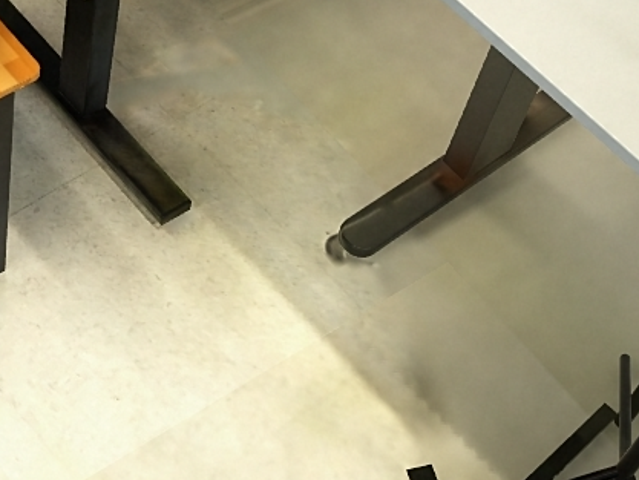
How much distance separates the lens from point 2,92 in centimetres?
218.2

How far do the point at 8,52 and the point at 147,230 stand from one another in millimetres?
637

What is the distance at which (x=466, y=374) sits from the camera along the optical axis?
274.7 cm

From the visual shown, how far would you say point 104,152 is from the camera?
111.25 inches

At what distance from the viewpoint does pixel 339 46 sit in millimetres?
3131

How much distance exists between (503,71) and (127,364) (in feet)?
2.690

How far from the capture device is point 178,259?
9.079 feet

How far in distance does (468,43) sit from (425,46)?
3.69 inches

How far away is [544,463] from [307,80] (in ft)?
2.955

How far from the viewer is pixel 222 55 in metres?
3.059

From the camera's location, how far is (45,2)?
3051 mm

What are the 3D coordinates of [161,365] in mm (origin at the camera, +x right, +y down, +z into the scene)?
(-268, 214, 2639)

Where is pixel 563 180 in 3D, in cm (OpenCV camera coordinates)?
(47.0, -11.6, 304.2)

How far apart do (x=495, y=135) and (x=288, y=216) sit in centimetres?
41.0

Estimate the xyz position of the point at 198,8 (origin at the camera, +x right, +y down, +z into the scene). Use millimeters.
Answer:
(-243, -466, 3118)

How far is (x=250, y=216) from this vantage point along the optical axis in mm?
2851

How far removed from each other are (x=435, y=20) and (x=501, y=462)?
3.284ft

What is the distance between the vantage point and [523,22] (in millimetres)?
2240
